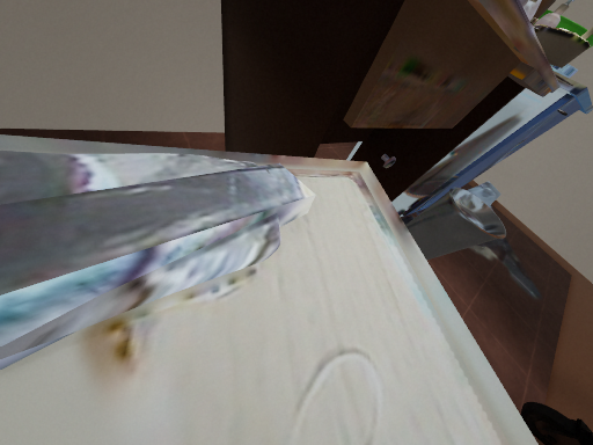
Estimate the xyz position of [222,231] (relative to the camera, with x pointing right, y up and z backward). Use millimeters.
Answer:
(-30, -4, -71)

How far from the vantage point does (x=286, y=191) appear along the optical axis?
0.097 m

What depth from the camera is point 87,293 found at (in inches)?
1.98

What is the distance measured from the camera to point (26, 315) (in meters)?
0.043

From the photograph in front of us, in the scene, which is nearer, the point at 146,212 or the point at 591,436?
the point at 146,212

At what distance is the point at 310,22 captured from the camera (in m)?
0.206

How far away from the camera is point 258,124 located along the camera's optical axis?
385mm

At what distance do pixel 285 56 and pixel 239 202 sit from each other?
298 millimetres

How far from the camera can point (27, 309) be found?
0.139ft

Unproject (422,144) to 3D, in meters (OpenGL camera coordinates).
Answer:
(0.613, 0.381, -0.840)

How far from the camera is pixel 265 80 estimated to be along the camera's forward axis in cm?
31.6

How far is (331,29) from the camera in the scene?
0.187 m

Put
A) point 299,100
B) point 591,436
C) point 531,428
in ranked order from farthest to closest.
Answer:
point 531,428 > point 591,436 > point 299,100

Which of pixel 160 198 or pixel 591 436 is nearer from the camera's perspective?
pixel 160 198

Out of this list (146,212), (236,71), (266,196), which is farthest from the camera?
(236,71)

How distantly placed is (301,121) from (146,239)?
0.272 metres

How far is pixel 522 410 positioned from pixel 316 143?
1.262 metres

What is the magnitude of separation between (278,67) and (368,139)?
94.4cm

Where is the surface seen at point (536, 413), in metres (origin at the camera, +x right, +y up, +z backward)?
(0.884, -0.701, -0.633)

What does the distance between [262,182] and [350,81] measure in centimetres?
20.0

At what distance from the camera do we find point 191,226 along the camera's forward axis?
0.063m

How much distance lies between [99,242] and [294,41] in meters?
0.318

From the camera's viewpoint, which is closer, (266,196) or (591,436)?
(266,196)
